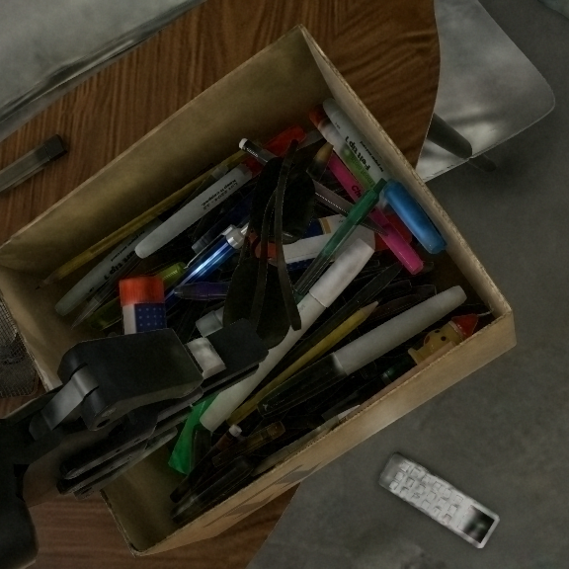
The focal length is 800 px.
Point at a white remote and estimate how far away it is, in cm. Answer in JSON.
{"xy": [424, 497], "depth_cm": 93.2}
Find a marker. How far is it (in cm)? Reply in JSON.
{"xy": [159, 237], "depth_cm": 46.5}
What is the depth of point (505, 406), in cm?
92.3
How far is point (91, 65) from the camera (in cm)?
99.5
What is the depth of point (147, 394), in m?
0.301
